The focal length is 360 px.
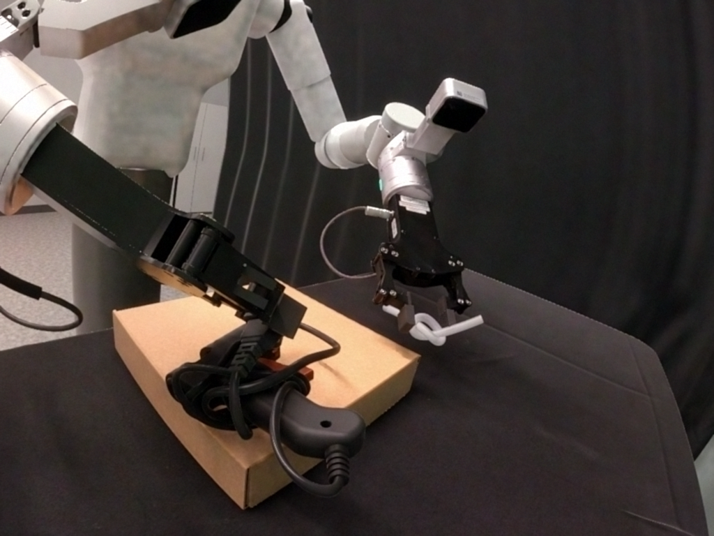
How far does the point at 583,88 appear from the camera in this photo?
0.78 metres

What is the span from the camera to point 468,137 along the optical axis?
104.0cm

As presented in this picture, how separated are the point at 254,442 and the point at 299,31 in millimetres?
642

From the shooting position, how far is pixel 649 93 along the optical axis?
0.64 metres

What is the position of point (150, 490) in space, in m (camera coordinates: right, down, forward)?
(-0.125, 0.135, 0.165)

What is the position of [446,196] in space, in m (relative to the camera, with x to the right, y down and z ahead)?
(0.290, -0.232, 1.132)

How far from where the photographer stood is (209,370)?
0.15 meters

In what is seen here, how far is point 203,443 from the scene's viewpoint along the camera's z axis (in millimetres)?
186

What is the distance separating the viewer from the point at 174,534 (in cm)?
14.3

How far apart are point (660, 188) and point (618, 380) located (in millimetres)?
599

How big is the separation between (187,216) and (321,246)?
0.26 metres

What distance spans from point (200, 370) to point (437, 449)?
0.20 m

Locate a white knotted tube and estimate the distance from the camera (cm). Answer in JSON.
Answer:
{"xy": [438, 338], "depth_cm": 29.7}

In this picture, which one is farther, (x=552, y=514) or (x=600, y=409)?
(x=600, y=409)

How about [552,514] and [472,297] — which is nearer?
[552,514]

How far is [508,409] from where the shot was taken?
334mm

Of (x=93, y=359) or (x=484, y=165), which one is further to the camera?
(x=484, y=165)

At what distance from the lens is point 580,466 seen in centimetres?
25.5
